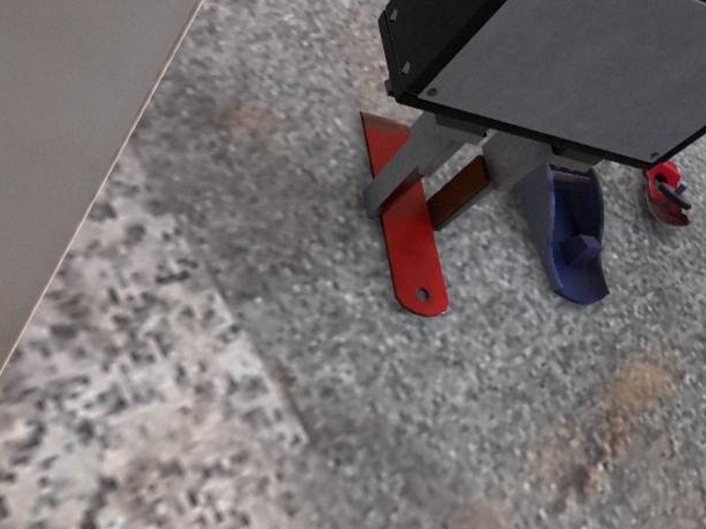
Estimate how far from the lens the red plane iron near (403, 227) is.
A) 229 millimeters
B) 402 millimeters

B

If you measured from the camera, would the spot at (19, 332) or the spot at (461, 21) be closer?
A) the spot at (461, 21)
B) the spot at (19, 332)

B

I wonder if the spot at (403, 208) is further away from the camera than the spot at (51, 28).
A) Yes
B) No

A

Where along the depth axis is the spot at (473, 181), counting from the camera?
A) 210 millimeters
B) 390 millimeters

B

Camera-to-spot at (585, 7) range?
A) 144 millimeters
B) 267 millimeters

B

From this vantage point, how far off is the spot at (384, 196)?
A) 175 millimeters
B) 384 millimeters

B

